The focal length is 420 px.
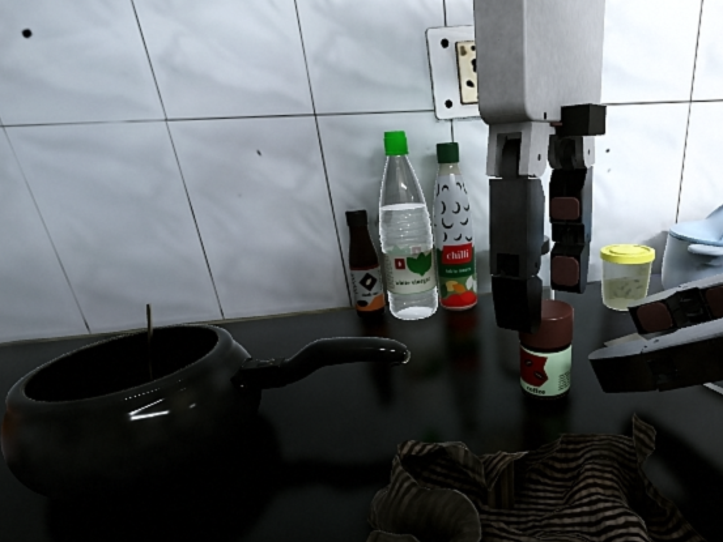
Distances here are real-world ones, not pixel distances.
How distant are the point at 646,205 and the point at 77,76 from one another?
0.855m

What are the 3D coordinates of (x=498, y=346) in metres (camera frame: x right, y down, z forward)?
(0.190, 0.101, 0.518)

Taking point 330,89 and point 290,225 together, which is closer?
point 330,89

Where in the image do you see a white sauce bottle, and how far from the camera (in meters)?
(462, 257), 0.635 meters

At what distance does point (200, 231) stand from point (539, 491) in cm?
62.3

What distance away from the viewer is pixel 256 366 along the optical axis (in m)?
0.423

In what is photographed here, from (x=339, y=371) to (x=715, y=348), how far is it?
40.7 centimetres

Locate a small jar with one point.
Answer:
[552, 387]

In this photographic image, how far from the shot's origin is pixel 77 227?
30.09 inches

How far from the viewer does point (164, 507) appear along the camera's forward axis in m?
0.370

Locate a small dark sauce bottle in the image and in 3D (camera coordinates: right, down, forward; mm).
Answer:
(370, 272), at (34, 6, 669)

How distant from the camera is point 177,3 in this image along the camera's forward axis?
2.184 feet

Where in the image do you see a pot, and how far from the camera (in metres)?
(80, 418), 0.367 metres

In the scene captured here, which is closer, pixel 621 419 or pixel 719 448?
pixel 719 448

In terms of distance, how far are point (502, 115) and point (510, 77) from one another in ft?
0.079

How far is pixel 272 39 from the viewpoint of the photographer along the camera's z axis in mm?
659

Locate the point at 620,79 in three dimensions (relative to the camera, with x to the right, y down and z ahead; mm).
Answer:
(415, -304, 598)

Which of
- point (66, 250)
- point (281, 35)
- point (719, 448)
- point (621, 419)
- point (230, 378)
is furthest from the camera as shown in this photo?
point (66, 250)

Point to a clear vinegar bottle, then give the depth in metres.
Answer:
(400, 179), 0.610 metres

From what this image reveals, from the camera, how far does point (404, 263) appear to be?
0.626 meters

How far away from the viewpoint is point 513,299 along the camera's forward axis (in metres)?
0.319

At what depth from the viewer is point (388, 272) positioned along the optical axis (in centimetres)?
64.9
